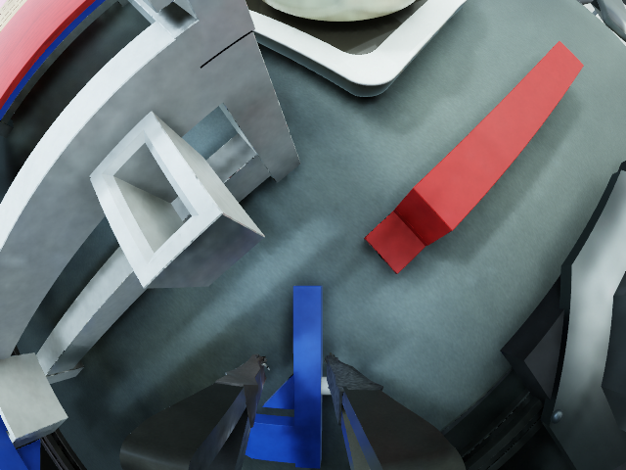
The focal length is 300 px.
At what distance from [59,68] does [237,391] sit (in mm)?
392

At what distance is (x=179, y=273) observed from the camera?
6.8 cm

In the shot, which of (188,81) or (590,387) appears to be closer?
(188,81)

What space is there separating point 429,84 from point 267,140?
4.82 inches

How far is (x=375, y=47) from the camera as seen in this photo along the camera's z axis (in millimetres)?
140

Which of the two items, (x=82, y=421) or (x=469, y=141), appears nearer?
(x=469, y=141)

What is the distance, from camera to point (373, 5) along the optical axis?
11.8 cm

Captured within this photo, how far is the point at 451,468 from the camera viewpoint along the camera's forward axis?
0.049 m

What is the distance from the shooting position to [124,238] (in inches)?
2.41

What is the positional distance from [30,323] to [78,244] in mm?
213

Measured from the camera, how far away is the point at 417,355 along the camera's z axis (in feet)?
0.480

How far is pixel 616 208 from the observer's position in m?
0.107

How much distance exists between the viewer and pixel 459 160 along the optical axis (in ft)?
0.410

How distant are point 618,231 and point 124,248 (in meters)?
0.225

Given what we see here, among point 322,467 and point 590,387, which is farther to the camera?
point 322,467

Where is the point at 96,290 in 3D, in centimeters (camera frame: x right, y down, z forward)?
(-11.5, 2.9, 12.7)

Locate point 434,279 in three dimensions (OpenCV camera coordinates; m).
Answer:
(0.066, 0.024, 0.151)

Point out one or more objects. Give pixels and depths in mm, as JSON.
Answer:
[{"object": "red bracket", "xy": [441, 217], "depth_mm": 122}, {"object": "table", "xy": [187, 47], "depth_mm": 58}]
